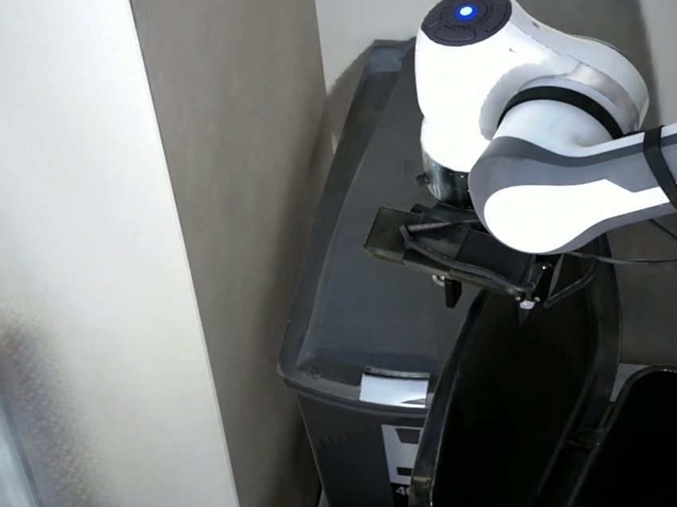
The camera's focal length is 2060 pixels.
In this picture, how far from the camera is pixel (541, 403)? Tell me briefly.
Close to 2.04 metres.
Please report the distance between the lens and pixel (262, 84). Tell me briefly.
I'd estimate 2.11 metres.
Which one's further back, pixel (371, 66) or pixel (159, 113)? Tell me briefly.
The more distant is pixel (371, 66).
